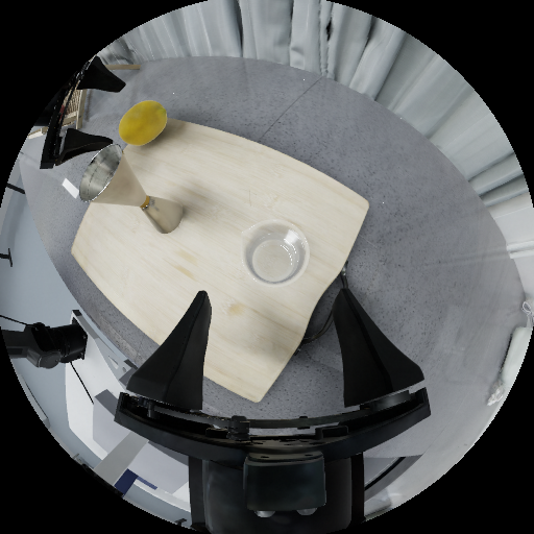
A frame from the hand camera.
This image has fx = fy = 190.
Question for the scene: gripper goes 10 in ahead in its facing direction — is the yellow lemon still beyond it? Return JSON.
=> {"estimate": false}
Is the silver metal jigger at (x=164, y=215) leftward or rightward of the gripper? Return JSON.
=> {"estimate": "left"}
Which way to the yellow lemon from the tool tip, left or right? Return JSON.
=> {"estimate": "left"}
